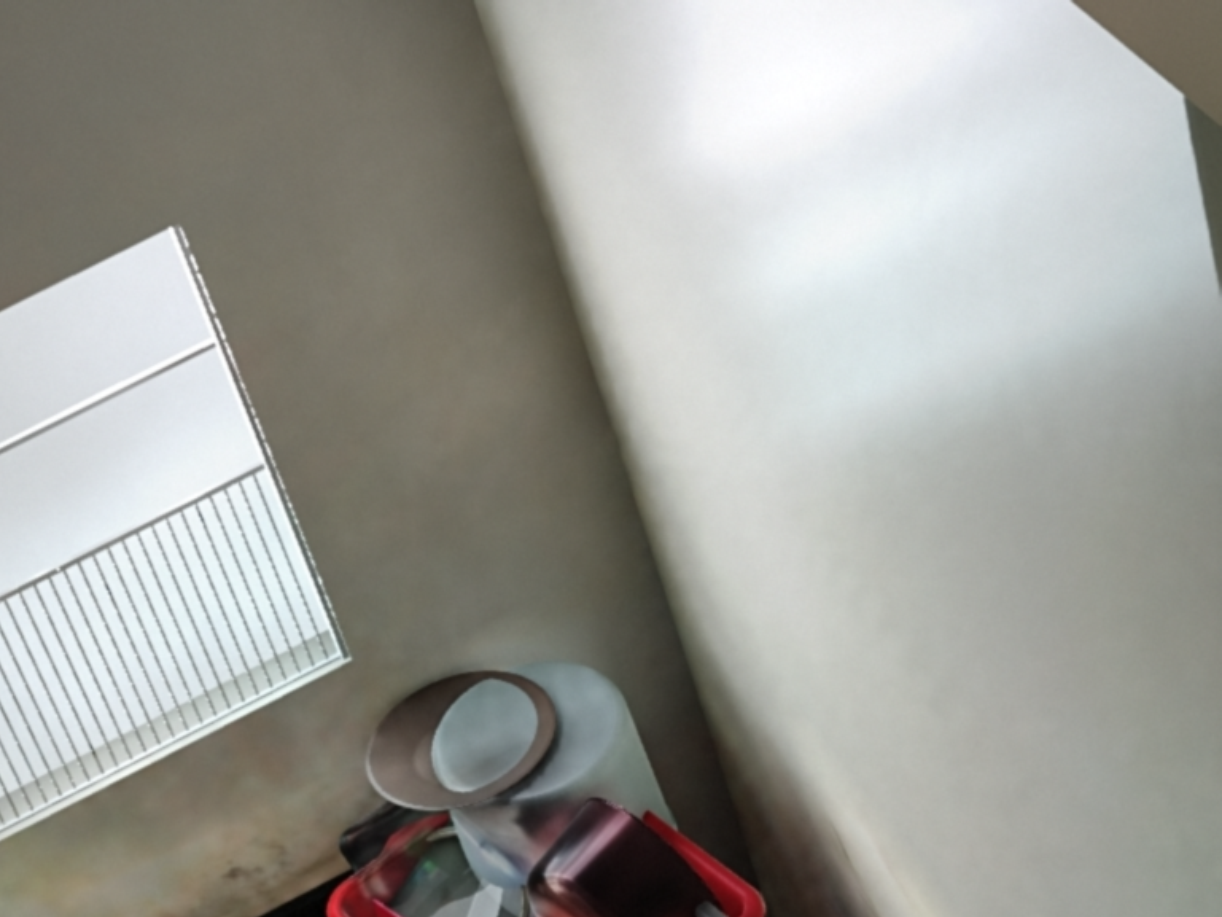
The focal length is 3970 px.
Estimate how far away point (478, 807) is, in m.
4.32
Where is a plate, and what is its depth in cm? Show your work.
Position in the image: (395, 761)
Edges: (366, 772), (555, 709)
Span in the image = sqrt((555 - 366)**2 + (772 - 709)**2) = 199 px
Real span ~ 22.0 cm
Distance from the camera = focal length * real span / span in the image = 3970 * 22.0 / 199 = 438.9 cm
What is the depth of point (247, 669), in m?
4.38
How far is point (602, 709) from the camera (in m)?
4.36
